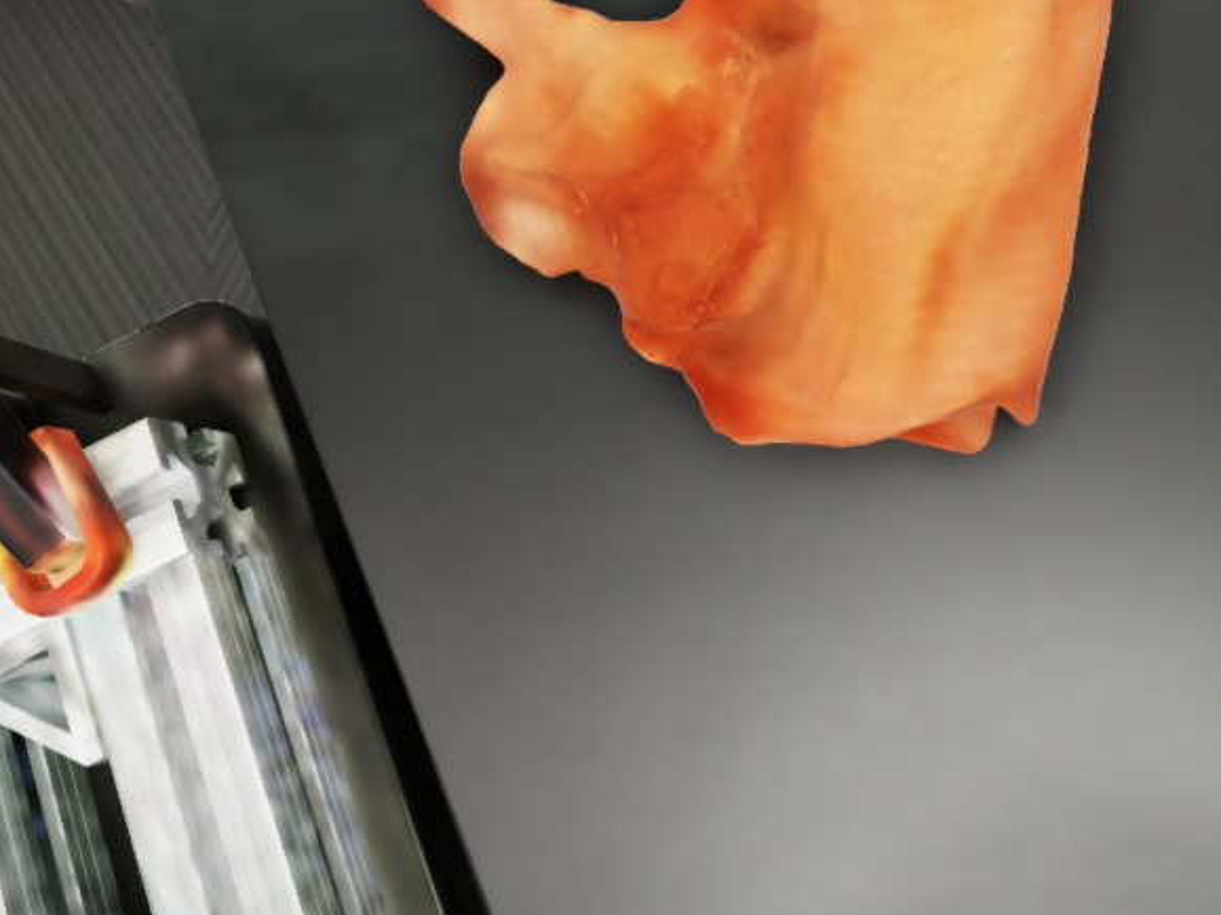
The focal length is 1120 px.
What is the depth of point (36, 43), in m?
1.372
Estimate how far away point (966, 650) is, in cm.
24.0
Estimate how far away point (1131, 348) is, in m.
0.244
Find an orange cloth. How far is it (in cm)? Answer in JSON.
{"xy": [871, 258], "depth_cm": 23.0}
